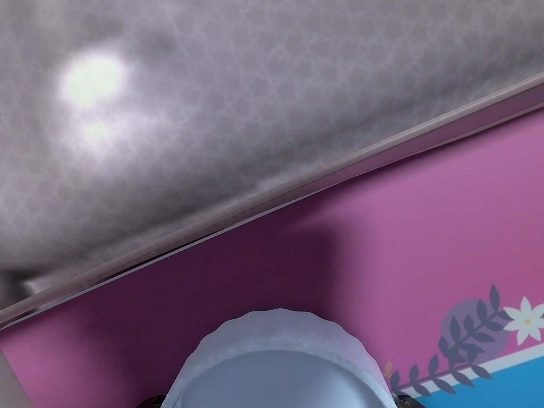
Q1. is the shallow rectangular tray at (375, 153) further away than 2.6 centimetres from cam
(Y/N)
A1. Y

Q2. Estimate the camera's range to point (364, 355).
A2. about 8.1 centimetres

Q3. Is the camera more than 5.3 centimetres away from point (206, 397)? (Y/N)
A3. Y

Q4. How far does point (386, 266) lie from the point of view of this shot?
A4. about 8.7 centimetres

